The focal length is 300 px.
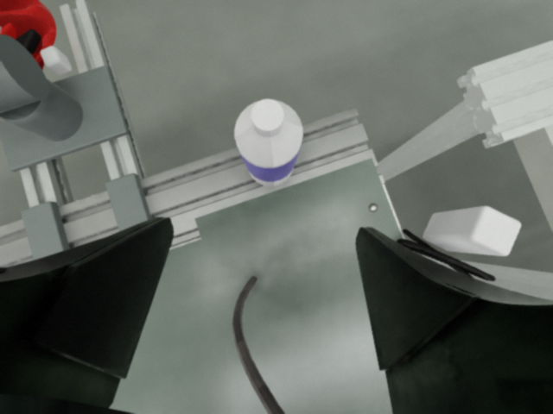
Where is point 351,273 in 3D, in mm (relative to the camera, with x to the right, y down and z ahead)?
(76, 68, 309)

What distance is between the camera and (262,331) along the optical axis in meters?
0.305

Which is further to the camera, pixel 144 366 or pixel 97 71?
pixel 97 71

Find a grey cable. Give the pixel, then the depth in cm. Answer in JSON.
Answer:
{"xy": [262, 389], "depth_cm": 16.4}

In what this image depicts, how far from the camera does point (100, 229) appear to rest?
1.046ft

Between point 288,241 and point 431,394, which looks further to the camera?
point 288,241

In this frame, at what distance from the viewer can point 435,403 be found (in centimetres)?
8.2

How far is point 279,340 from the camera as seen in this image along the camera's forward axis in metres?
0.304

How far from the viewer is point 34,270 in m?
0.078

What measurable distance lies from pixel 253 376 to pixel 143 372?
18.9cm

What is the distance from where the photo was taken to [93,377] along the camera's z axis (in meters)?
0.098

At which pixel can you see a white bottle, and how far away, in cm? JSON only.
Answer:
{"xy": [276, 143], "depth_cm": 20.3}

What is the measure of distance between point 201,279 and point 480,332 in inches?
10.91

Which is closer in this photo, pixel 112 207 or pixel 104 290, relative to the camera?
pixel 104 290

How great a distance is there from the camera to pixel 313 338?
304mm

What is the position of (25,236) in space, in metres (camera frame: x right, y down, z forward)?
(-0.264, 0.031, 0.319)

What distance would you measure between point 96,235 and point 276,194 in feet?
0.654

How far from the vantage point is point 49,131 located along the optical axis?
0.972 feet

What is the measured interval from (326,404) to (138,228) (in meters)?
0.276
